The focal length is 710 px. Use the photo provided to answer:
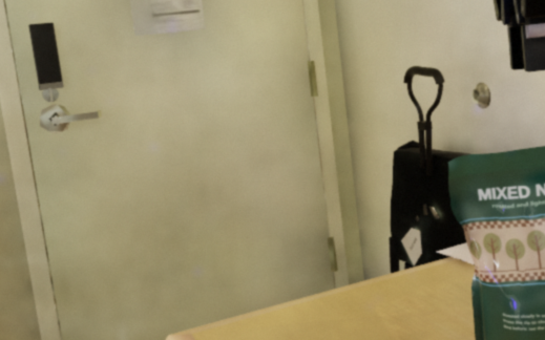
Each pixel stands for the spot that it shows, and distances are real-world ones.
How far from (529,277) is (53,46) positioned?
70.88 inches

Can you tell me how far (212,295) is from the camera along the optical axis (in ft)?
7.873

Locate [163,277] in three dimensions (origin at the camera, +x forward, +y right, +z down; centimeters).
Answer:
(233.8, -34.2, 34.1)

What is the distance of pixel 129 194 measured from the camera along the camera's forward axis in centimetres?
226.8

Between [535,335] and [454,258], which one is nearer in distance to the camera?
[535,335]

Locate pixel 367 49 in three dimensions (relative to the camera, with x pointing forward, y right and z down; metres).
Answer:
(2.239, 0.304, -0.388)

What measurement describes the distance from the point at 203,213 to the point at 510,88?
44.99 inches

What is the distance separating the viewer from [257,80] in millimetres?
2348

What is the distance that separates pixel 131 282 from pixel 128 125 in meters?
0.495

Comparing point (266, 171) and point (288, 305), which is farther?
point (266, 171)

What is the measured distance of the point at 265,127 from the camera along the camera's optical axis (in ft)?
7.803

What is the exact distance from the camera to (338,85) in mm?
2456

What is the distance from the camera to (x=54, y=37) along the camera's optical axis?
6.924ft

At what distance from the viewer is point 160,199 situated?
7.547 feet

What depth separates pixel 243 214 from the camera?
7.859ft

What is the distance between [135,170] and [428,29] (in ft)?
3.301
